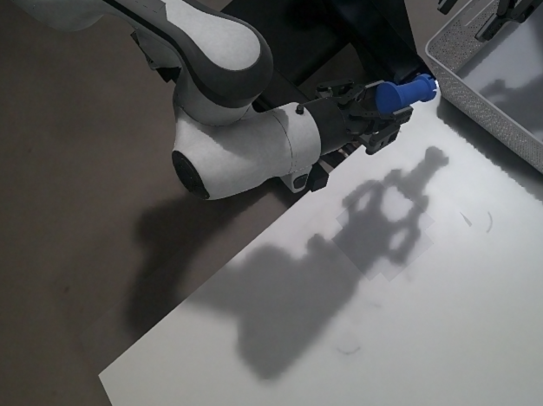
Question: Report the point-to-point distance between the point at [94, 317] and the point at [230, 248]. Use cm.
Answer: 59 cm

Question: Report the point-to-point distance between the point at [454, 112] and the point at [449, 247]. Use cm.
Answer: 24 cm

Question: Report the point-to-point distance between the point at [78, 267] and the point at [149, 31]. Use cm.
Answer: 171 cm

Question: the depth at the point at [449, 247] in cm?
Answer: 87 cm

Question: Of the point at [230, 248] and the point at [454, 112], which is a longer way from the camera?
Answer: the point at [230, 248]

Question: How far off is the point at [149, 31] from whoever took this picture in cm?
Answer: 61 cm

Question: Range to the point at [94, 317] in cm?
Answer: 202 cm

Question: How far into the scene is the point at [78, 267], counting from the camera in cm?
Answer: 213 cm

